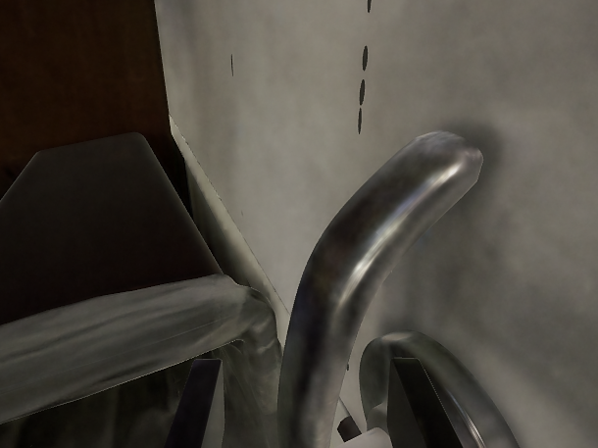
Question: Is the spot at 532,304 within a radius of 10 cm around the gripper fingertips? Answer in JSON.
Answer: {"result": true}

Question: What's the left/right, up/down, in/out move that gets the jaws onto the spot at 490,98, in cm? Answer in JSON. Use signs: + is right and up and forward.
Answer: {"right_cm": 5.4, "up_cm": 7.5, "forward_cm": 2.5}

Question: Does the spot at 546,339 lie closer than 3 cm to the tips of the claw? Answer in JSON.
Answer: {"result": false}

